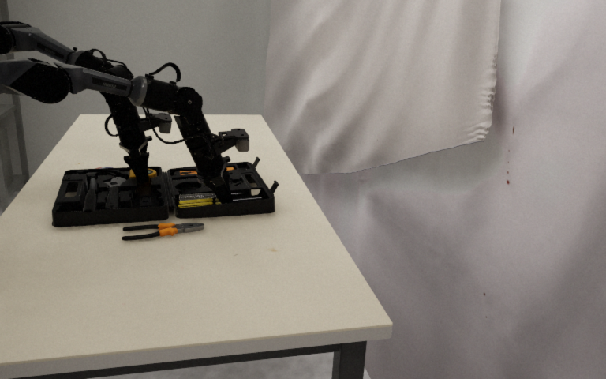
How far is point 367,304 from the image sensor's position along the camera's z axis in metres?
0.84

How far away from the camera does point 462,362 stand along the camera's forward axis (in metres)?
1.21

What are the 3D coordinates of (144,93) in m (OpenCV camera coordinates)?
(-0.293, -0.176, 1.008)

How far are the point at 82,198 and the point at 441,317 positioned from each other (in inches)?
33.56

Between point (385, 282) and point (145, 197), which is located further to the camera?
point (385, 282)

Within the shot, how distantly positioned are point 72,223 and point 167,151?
1.793ft

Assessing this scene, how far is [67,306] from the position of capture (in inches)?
31.36

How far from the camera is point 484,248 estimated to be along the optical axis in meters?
1.12

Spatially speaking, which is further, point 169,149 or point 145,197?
point 169,149

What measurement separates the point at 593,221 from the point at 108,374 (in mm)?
759

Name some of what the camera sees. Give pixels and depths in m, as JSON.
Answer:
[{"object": "adjustable wrench", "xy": [114, 183], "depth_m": 1.230}, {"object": "black toolbox", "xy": [132, 206], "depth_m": 1.142}, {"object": "pliers", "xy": [192, 227], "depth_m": 1.056}]

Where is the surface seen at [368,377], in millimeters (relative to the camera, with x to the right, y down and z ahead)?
(217, 628, 1828)

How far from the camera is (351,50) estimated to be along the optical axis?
169.4cm

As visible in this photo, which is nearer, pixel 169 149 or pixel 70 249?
pixel 70 249

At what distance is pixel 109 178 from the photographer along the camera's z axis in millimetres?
1245

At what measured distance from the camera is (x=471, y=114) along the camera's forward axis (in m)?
1.06

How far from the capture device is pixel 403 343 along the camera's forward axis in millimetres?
1521

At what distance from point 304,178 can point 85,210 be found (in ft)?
5.02
